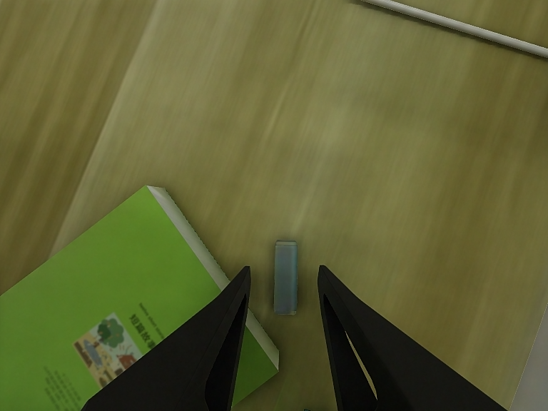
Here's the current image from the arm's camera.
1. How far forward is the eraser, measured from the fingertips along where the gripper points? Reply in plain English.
1.0 centimeters or so.
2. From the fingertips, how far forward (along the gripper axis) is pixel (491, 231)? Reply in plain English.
Roughly 3.6 centimeters.
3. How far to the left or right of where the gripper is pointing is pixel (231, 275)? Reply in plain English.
3.9 centimeters left or so.
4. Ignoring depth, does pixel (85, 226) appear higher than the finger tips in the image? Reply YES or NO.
YES.
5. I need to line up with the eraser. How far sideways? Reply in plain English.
Roughly 0.4 centimeters right.
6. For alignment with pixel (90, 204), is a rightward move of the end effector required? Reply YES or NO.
NO
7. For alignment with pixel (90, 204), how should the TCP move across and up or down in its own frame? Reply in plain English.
Move the gripper 15.2 centimeters left and 2.3 centimeters up.
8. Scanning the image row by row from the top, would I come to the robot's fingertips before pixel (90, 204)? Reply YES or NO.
NO.
